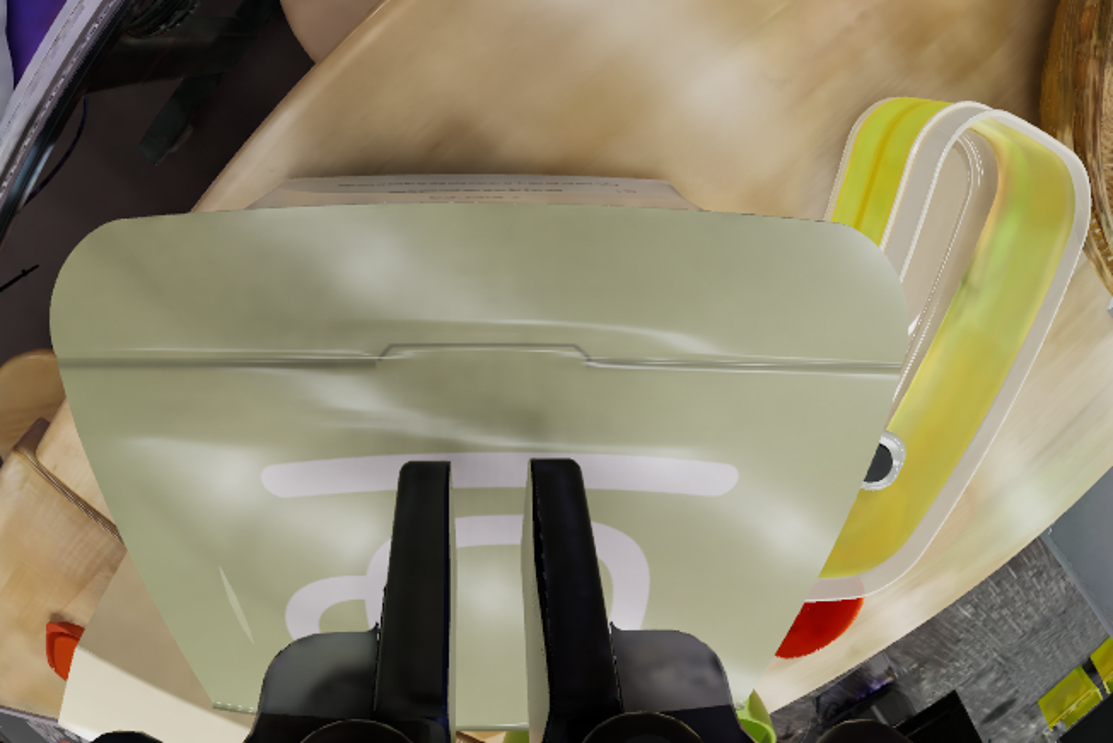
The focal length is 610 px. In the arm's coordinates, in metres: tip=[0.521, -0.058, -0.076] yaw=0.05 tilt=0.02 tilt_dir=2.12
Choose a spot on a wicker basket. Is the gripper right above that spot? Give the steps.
Wicker basket: at (1057, 123)
Going straight down, the gripper lands at: (488, 452)
Offset right in the image: about 0.256 m
Offset up in the image: about 0.071 m
Image right, in the arm's axes = (cos(yaw), sin(yaw)) = (cos(0.05), sin(0.05)) = (0.999, 0.050)
Image up, in the arm's axes = (-sin(yaw), cos(yaw)) = (-0.050, 0.999)
Move = offset right * image right + offset up * image up = 0.256 * (0.999, 0.050) + 0.071 * (-0.050, 0.999) = (0.252, 0.084) m
Goal = tip + move = (0.521, -0.058) + (0.252, 0.084) = (0.773, 0.026) m
Length of the move = sqrt(0.252^2 + 0.084^2) = 0.266 m
Lined up (within 0.02 m)? 0.266 >= 0.02, so no
